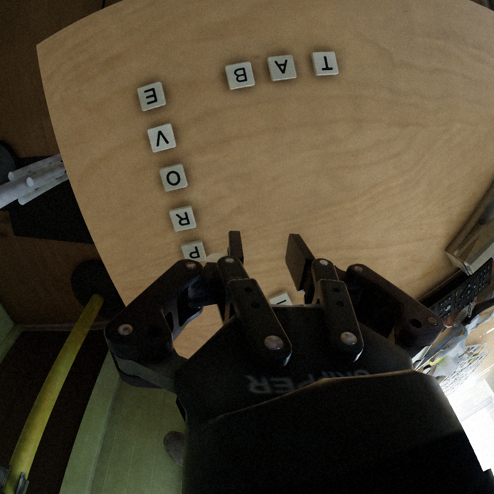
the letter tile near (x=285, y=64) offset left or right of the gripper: Right: 1.9 centimetres
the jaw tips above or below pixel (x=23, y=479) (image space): Above
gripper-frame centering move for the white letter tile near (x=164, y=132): Left: 6.9 centimetres / up: 7.2 centimetres
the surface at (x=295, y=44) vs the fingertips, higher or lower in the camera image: Higher
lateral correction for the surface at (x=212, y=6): Left: 3.4 centimetres
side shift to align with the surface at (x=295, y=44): Right: 2.8 centimetres
